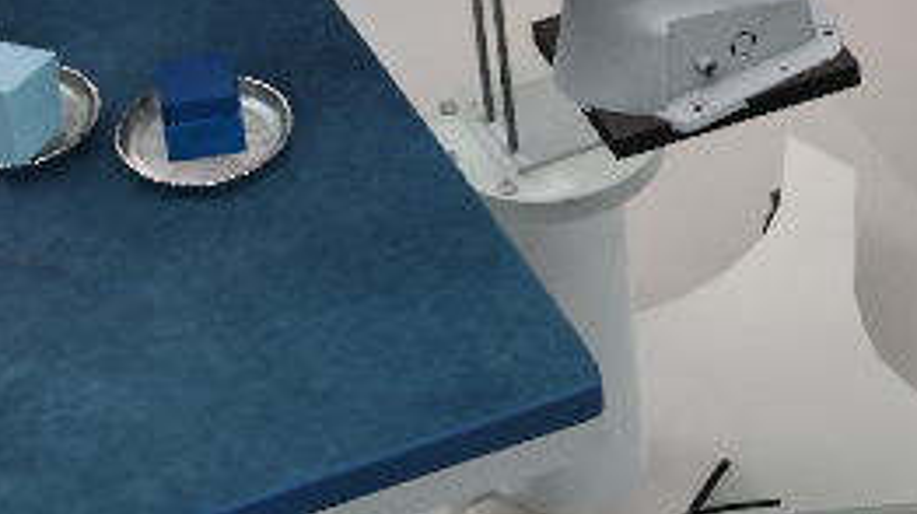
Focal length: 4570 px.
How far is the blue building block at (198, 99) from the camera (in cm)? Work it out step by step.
True size: about 8.0 cm
Edge pixels: (193, 56), (207, 157)
Size in the image = sqrt((207 - 193)^2 + (157 - 56)^2) = 102 px
Depth = focal length * true size / size in the image = 4570 * 8.0 / 102 = 358.4 cm
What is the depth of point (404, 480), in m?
3.28
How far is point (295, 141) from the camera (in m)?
3.57
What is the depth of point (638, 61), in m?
3.48
